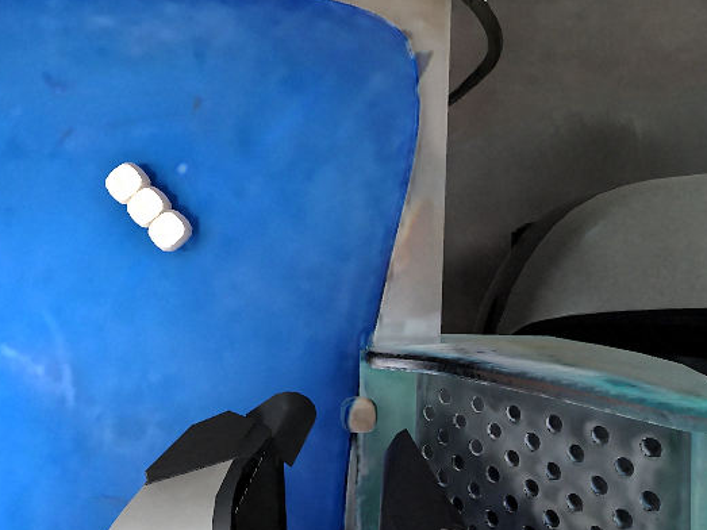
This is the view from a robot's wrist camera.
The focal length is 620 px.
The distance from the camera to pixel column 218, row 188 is 0.163 m.
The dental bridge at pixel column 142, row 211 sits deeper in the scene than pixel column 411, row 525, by 0.045 m.
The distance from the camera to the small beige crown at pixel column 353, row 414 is 0.158 m.
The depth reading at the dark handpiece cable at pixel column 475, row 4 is 0.164 m.
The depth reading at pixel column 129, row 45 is 0.163 m.
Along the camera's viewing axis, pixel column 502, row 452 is 0.142 m out.
